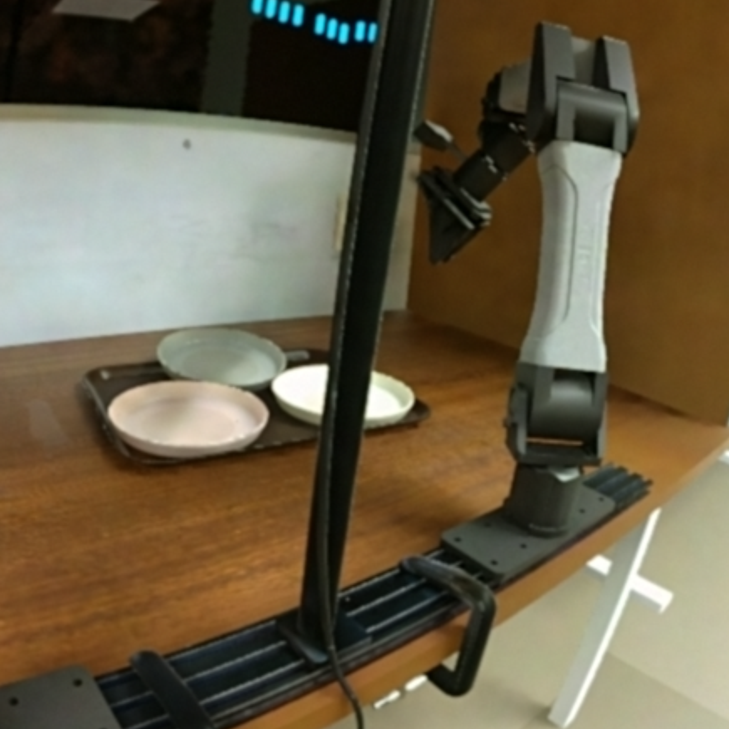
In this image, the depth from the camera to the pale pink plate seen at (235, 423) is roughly 70.6 cm.
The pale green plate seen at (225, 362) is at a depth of 87.2 cm.
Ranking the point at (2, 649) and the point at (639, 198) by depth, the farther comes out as the point at (639, 198).
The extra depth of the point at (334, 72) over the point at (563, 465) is 65.6 cm.
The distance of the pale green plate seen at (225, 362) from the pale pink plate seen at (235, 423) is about 18.8 cm.
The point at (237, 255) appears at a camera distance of 110.9 cm.
